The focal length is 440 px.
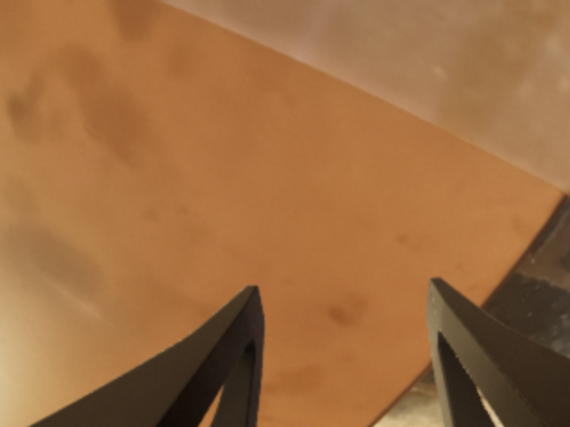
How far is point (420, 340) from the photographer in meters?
0.304

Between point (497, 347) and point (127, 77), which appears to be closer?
point (497, 347)

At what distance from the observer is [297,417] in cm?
36.9

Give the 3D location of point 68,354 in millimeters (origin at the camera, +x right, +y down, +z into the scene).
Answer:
(-203, 136, 363)

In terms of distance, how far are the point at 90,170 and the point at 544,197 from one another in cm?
28.4

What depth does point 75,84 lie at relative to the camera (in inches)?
9.04

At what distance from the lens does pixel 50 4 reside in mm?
206

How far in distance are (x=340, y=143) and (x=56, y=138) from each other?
17.7 cm

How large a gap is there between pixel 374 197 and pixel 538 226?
0.366ft

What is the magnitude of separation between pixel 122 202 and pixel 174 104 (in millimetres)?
78

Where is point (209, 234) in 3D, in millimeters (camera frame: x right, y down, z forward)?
(-47, 14, 272)

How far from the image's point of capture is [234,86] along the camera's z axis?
221mm

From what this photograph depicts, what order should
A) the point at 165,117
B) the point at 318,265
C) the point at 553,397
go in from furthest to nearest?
the point at 318,265, the point at 165,117, the point at 553,397

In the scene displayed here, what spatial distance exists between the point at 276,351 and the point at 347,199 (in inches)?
5.57

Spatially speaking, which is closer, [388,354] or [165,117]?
[165,117]

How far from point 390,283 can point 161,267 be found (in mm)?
153

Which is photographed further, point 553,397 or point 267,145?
point 267,145

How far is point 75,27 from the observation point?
0.212m

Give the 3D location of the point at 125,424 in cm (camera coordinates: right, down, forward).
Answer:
(-2.3, 3.0, 5.4)

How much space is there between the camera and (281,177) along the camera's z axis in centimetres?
24.6

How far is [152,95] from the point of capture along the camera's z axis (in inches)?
8.99

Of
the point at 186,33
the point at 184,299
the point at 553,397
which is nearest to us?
the point at 553,397

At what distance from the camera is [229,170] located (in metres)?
0.247
